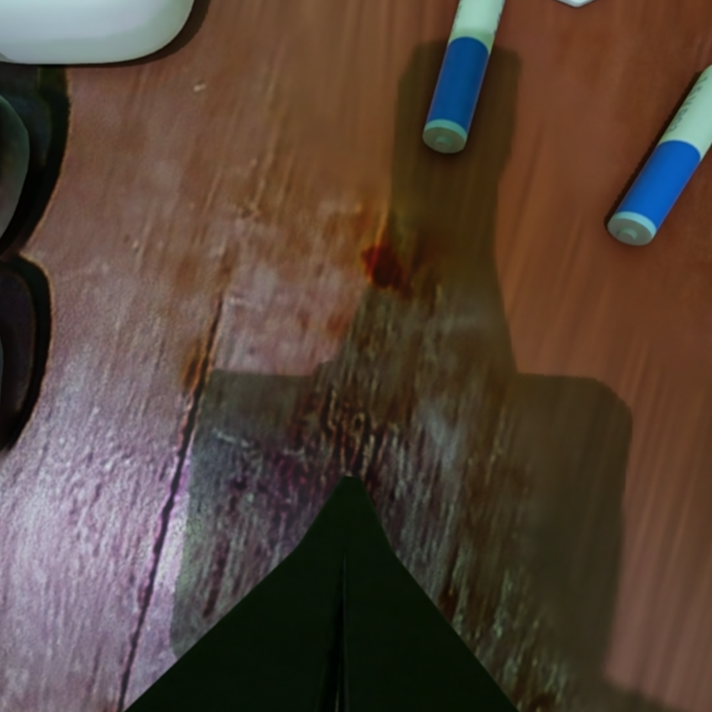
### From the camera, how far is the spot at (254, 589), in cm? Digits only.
5.7

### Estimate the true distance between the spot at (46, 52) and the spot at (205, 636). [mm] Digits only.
128

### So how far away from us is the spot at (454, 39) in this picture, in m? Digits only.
0.108

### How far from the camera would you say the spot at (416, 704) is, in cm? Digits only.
4.1

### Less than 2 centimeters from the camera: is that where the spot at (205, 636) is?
No.

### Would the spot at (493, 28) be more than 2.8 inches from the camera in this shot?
Yes.

